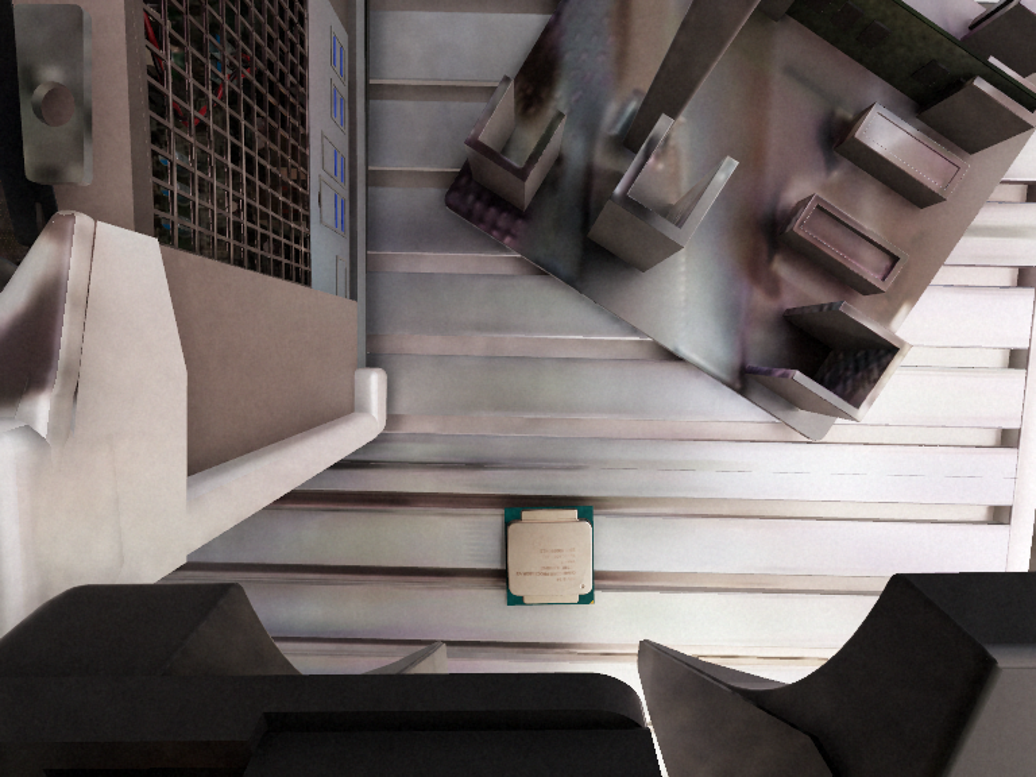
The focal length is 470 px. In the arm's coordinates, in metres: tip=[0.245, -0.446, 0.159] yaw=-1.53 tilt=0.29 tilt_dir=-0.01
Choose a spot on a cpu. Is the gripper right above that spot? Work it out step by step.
Cpu: at (548, 538)
Spot straight below the gripper: (532, 536)
Gap right in the picture ≈ 0.008 m
Gap up in the picture ≈ -0.002 m
Picture right, in the arm's axes = (cos(yaw), sin(yaw)) = (cos(-1.53), sin(-1.53)) = (0.041, -0.999)
Picture up, in the arm's axes = (-sin(yaw), cos(yaw)) = (0.999, 0.041)
Move = gap right × picture right + gap up × picture up = 0.008 × (0.041, -0.999) + (-0.002) × (0.999, 0.041) = (-0.002, -0.008) m
New position = tip + move = (0.245, -0.446) + (-0.002, -0.008) = (0.243, -0.454) m
Distance to move = √((-0.002)² + (-0.008)²) = 0.008 m
Lined up (within 0.02 m)? 0.008 < 0.02, so yes
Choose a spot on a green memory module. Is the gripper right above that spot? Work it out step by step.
Green memory module: at (881, 33)
Spot straight below the gripper: (532, 536)
Gap right in the picture ≈ 0.152 m
Gap up in the picture ≈ 0.224 m
Picture right, in the arm's axes = (cos(yaw), sin(yaw)) = (cos(-1.53), sin(-1.53)) = (0.041, -0.999)
Picture up, in the arm's axes = (-sin(yaw), cos(yaw)) = (0.999, 0.041)
Move = gap right × picture right + gap up × picture up = 0.152 × (0.041, -0.999) + 0.224 × (0.999, 0.041) = (0.230, -0.143) m
New position = tip + move = (0.245, -0.446) + (0.230, -0.143) = (0.475, -0.589) m
Distance to move = √(0.230² + (-0.143)²) = 0.271 m
Lined up (within 0.02 m)? 0.271 ≥ 0.02, so no
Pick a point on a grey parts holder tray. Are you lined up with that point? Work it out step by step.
Grey parts holder tray: at (729, 146)
Spot straight below the gripper: (532, 536)
Gap right in the picture ≈ 0.097 m
Gap up in the picture ≈ 0.187 m
Picture right, in the arm's axes = (cos(yaw), sin(yaw)) = (cos(-1.53), sin(-1.53)) = (0.041, -0.999)
Picture up, in the arm's axes = (-sin(yaw), cos(yaw)) = (0.999, 0.041)
Move = gap right × picture right + gap up × picture up = 0.097 × (0.041, -0.999) + 0.187 × (0.999, 0.041) = (0.191, -0.089) m
New position = tip + move = (0.245, -0.446) + (0.191, -0.089) = (0.436, -0.535) m
Distance to move = √(0.191² + (-0.089)²) = 0.211 m
Lined up (within 0.02 m)? 0.211 ≥ 0.02, so no
